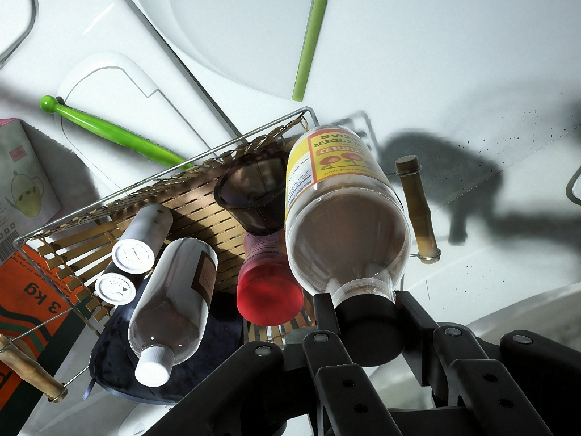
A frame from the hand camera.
[request] depth check: the white rounded panel at (95, 80) beyond the clear bottle at (369, 224)?
[reply] yes
[request] depth check: point (569, 16) beyond point (88, 343)?
[reply] no
[request] depth check: point (151, 31) beyond point (489, 187)?
[reply] no
